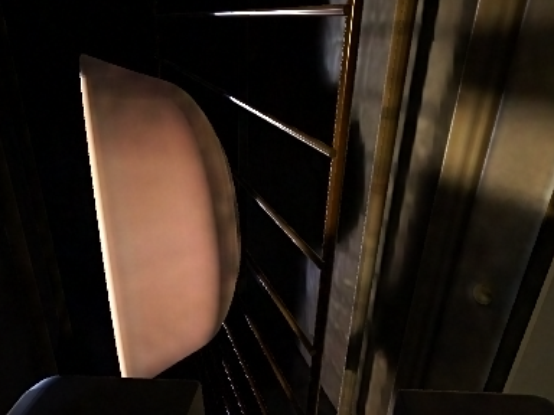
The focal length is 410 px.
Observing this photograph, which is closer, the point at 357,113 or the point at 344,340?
the point at 357,113

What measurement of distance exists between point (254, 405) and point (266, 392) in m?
0.013

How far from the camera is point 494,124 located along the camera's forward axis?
12.7cm

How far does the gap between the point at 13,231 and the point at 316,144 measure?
0.182 meters

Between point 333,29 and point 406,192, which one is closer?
point 406,192

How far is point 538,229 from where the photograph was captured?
11.6cm

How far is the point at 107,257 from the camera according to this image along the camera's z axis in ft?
0.326

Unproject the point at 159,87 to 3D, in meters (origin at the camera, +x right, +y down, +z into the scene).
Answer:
(-0.036, -0.038, 0.130)

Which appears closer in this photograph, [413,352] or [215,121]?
[413,352]

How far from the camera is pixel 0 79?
261 mm

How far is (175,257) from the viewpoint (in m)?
0.111

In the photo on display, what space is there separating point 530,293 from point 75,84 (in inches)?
13.23

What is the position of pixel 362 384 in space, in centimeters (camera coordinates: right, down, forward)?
(5.1, 10.5, 24.3)

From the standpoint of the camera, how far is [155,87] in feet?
0.423

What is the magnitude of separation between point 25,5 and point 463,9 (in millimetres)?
298

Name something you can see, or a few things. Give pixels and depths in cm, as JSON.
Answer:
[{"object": "pink dish", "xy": [137, 172], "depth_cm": 10.7}]

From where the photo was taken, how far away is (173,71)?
0.353m

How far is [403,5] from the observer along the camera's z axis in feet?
0.440
